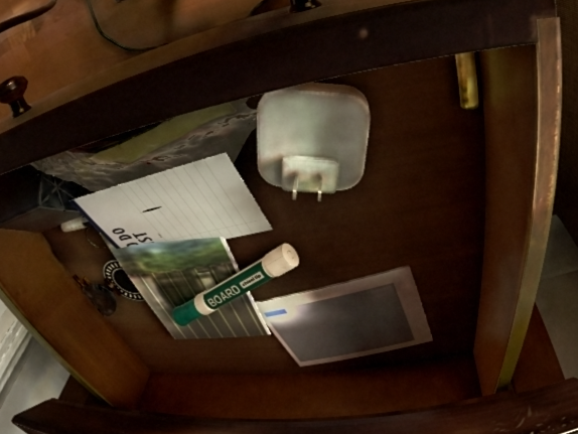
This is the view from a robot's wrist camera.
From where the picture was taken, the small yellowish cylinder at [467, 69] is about 16.9 cm away.
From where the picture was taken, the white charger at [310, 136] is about 19.5 cm away.
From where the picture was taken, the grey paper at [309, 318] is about 30.9 cm away.
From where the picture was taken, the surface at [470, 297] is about 28.1 cm away.
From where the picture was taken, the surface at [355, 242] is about 25.8 cm away.
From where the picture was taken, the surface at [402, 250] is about 25.8 cm away.
